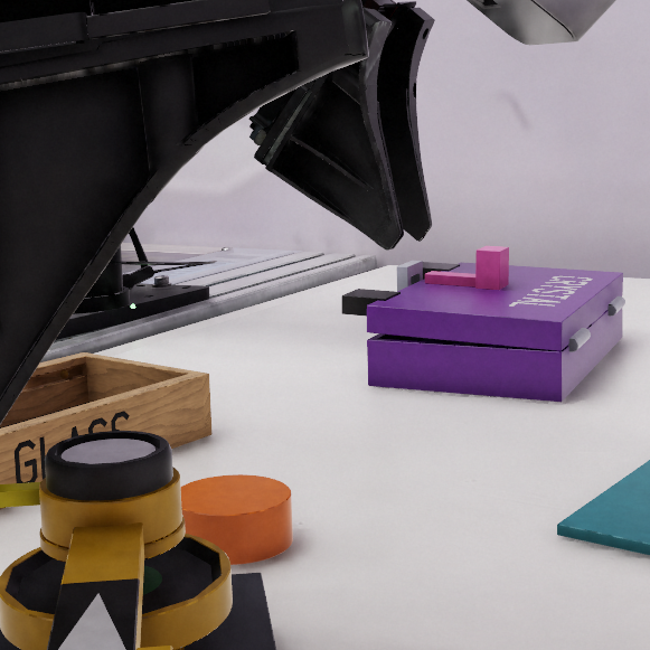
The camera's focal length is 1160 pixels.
<question>Tell me how far into the scene the purple case at pixel (550, 329) sits, measured from the camera. Report lengths in millimeters.</question>
<answer>497 mm</answer>
<question>How far from the camera would you say point (130, 145) is in millimeters?</question>
<answer>223 mm</answer>
<question>ok so point (401, 584) and point (622, 467), which one is further away from the camera in this shot</question>
<answer>point (622, 467)</answer>
<question>From where the camera is, is point (608, 568) the more distant one compared to point (132, 498)?</question>
<answer>yes</answer>
<question>distance from camera to point (426, 331) in millimeters?</question>
<answer>520 mm</answer>
<question>How far away from the viewer does point (622, 426) sit in millimeters?</question>
<answer>467 mm</answer>
<question>Distance between point (622, 467) and the purple case at pixel (550, 329) please
Report lengths in millimeters.</question>
<answer>92 mm</answer>
